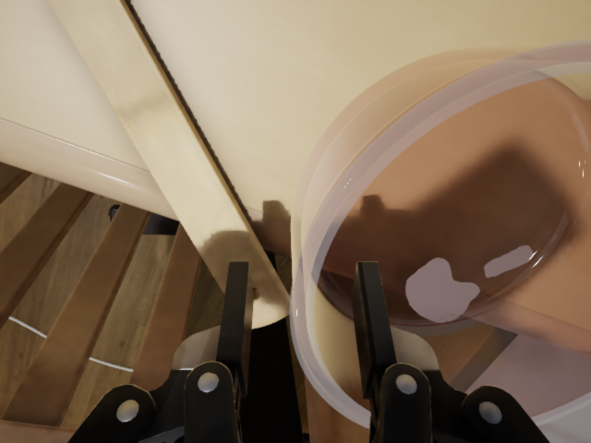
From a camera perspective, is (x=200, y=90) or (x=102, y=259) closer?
(x=200, y=90)

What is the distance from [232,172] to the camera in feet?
0.552

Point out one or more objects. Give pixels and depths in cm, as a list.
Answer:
- wooden chair [62,375]: 19.1 cm
- wooden spatula [169,133]: 15.0 cm

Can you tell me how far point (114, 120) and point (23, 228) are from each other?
148mm

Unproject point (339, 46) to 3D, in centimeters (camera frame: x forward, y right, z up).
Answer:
(15.0, 1.6, 6.6)

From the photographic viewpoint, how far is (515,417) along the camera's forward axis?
0.304 ft

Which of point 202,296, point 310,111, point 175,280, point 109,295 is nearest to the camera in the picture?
point 310,111

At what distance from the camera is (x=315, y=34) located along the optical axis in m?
0.147

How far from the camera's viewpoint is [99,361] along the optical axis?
3.963ft

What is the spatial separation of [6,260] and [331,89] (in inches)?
8.15

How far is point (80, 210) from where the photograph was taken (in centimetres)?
29.4

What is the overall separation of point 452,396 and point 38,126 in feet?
0.546

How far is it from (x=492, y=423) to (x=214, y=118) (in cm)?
13.3

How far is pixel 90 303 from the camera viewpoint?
0.228 m

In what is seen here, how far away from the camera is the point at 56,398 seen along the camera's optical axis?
0.182 metres

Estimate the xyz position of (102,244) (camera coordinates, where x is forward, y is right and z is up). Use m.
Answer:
(0.267, -0.129, -0.015)

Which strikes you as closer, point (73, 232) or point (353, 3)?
point (353, 3)

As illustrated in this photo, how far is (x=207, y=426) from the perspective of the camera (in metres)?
0.091
